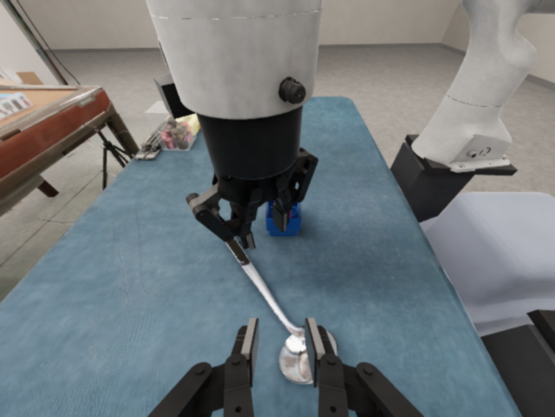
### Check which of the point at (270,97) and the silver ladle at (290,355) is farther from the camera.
silver ladle at (290,355)

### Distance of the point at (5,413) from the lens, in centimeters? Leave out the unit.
23.2

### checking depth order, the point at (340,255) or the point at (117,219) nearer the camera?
point at (340,255)

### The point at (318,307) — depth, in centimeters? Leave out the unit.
30.4

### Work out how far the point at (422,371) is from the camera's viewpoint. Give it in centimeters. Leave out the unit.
25.2

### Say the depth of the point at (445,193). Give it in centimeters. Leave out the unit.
58.0

